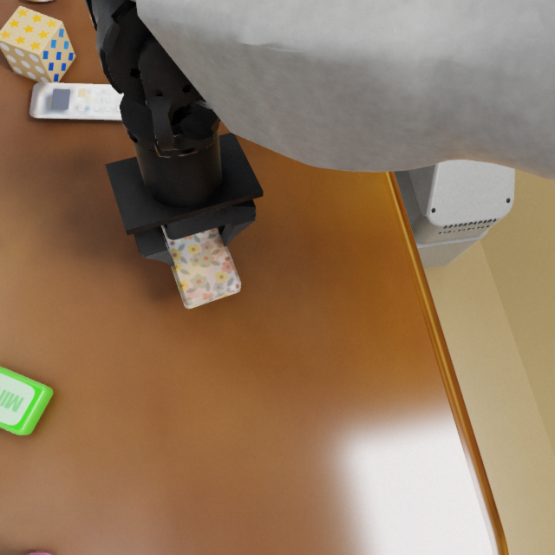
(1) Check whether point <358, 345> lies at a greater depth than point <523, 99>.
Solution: yes
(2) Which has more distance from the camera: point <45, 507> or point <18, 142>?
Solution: point <18, 142>
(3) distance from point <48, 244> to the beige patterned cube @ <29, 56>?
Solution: 8.7 inches
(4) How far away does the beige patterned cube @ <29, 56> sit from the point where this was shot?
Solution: 21.3 inches
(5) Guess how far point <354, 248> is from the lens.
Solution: 21.8 inches
